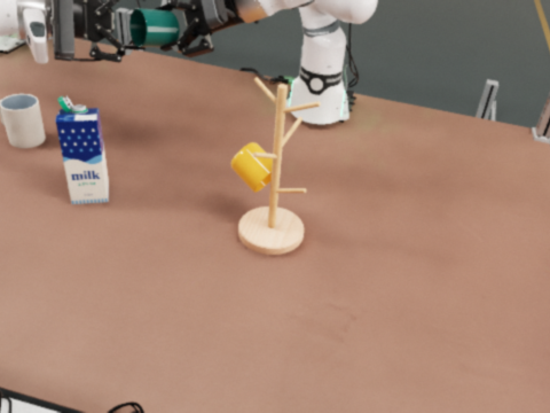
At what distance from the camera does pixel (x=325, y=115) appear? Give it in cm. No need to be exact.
153 cm.
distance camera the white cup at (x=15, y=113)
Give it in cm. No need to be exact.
131 cm.
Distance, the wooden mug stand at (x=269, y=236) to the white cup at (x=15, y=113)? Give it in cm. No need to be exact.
66 cm.
